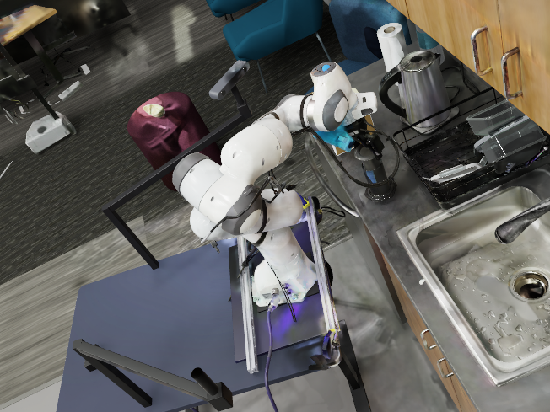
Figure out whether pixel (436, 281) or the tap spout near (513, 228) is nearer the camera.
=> The tap spout near (513, 228).
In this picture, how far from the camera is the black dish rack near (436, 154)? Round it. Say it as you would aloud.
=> One hundred seventy-five centimetres.
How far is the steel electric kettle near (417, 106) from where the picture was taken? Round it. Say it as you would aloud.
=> One hundred eighty-six centimetres.
